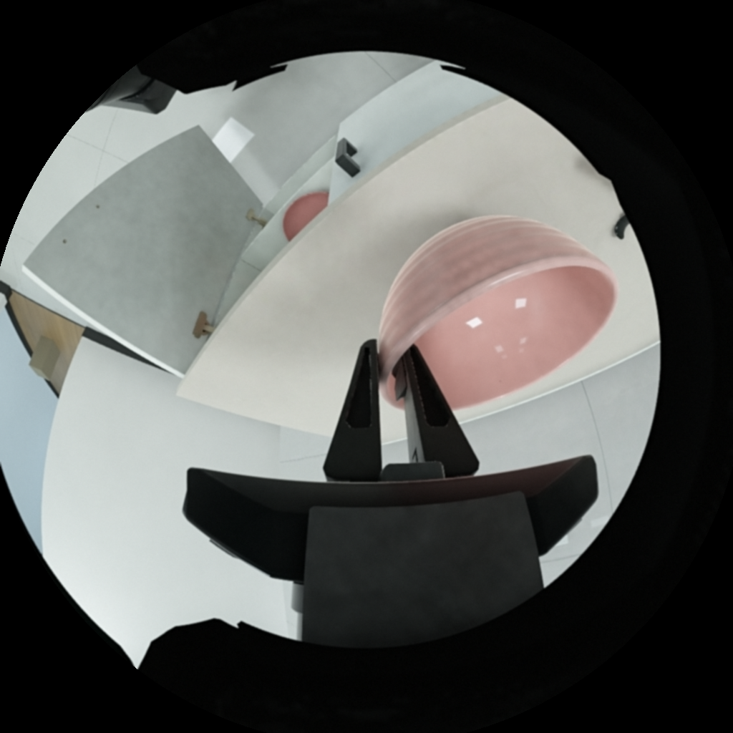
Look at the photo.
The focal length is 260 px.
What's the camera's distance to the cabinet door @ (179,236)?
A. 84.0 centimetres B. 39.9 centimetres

B

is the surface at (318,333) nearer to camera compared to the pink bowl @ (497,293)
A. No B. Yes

A

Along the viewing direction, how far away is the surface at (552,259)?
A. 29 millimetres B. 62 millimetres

B

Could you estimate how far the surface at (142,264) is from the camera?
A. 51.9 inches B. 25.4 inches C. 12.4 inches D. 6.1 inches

C

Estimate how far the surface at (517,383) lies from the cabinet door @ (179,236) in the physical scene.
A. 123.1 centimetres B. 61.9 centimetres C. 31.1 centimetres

B

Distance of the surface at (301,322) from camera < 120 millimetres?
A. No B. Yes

A

